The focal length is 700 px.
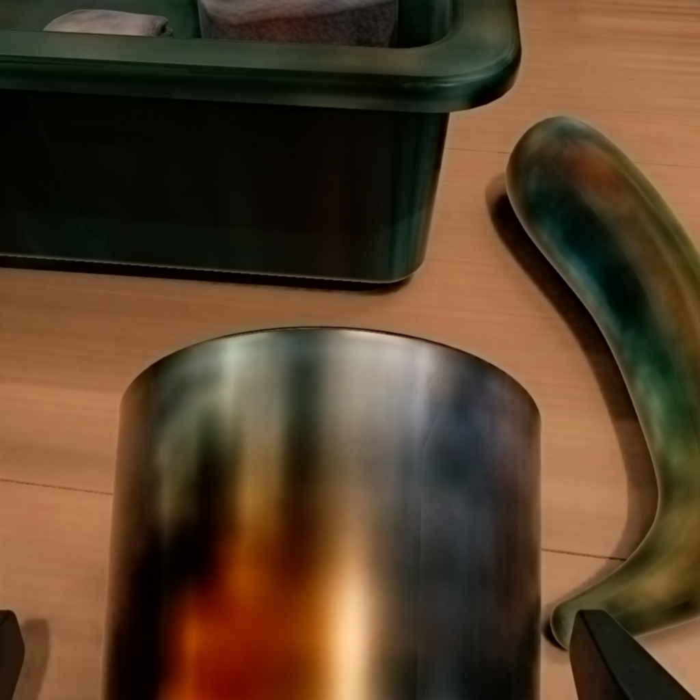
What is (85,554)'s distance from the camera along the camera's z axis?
15.4 centimetres

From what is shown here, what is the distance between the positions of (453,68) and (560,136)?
0.074 m

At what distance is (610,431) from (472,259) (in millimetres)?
67

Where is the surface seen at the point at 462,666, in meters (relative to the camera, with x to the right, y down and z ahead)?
(0.013, 0.038, 0.083)

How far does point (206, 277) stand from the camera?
0.675ft

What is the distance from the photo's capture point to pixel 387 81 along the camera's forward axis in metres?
0.133

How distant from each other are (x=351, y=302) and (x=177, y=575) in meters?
0.124

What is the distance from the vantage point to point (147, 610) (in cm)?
8.8

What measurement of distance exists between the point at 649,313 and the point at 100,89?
0.434 ft

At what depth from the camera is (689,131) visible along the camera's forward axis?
0.253 meters

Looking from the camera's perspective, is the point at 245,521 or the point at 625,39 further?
the point at 625,39

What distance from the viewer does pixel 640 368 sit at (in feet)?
0.543

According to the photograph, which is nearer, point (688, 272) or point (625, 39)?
point (688, 272)

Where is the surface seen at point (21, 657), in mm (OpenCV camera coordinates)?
(-52, 48, 109)

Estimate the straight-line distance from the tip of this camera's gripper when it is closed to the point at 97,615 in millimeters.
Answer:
58

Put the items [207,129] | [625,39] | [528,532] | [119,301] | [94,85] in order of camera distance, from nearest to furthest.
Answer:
[528,532] → [94,85] → [207,129] → [119,301] → [625,39]

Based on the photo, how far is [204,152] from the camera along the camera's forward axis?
16.5 centimetres

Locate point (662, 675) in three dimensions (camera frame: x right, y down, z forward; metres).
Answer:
(0.041, 0.043, 0.093)

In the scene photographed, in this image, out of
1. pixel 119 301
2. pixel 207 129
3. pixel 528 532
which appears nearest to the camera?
pixel 528 532

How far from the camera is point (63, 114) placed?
0.161 meters

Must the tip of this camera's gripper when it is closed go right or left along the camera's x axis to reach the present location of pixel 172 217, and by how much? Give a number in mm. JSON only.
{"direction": "left", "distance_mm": 38}

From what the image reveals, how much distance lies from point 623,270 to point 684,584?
0.252ft

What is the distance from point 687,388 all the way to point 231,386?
0.109 meters

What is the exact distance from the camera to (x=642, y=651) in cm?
9.7

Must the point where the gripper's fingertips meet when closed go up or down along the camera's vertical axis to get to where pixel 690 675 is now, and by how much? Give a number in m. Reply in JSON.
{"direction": "down", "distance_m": 0.020}

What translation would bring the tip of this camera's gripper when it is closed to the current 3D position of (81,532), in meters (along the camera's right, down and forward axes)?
(-0.052, -0.003, 0.048)

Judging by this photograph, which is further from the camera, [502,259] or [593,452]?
[502,259]
